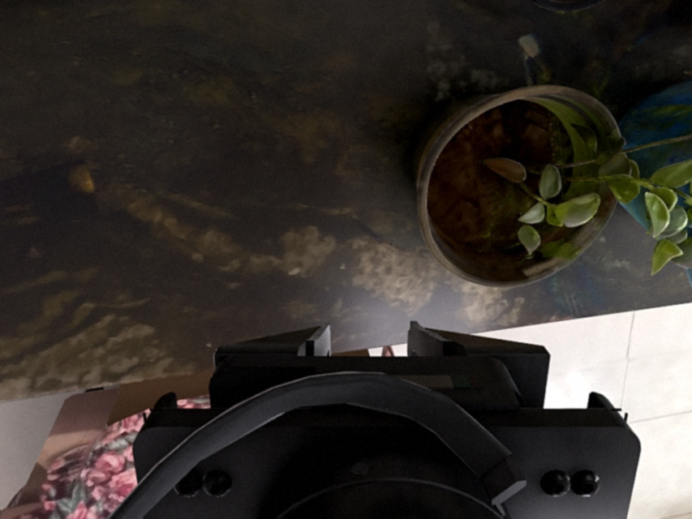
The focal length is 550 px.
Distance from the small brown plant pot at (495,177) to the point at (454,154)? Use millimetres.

30 mm

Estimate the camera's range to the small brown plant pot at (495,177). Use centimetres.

32.8 cm

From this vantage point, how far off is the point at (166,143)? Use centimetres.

32.7 cm

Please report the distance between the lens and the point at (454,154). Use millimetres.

318 mm

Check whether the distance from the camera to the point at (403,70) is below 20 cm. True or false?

false

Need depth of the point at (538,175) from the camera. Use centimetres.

32.9 cm

